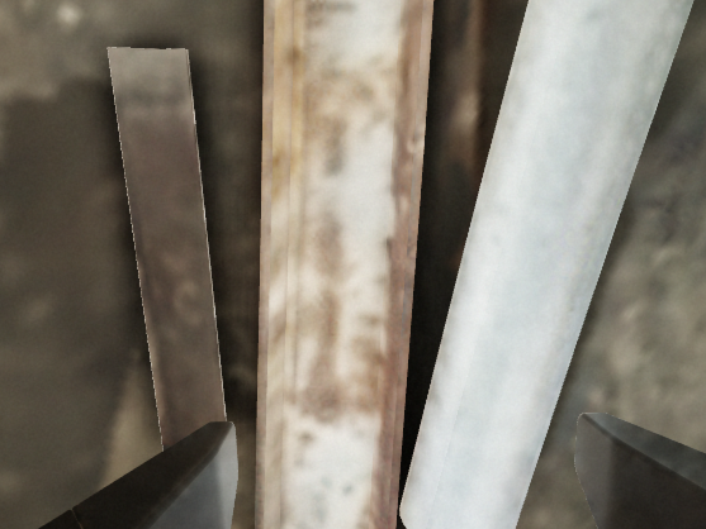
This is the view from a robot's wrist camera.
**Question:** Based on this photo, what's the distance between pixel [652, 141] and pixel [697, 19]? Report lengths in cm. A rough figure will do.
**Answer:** 3 cm

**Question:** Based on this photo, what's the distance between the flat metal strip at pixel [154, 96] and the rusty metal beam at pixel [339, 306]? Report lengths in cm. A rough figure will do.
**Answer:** 8 cm

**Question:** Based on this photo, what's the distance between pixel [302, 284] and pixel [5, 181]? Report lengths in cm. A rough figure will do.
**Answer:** 9 cm

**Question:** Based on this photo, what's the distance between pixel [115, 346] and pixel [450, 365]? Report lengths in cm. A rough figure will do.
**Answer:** 10 cm

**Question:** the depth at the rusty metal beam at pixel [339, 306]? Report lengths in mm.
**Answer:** 185 mm

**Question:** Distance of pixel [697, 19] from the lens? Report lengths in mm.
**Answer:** 178 mm

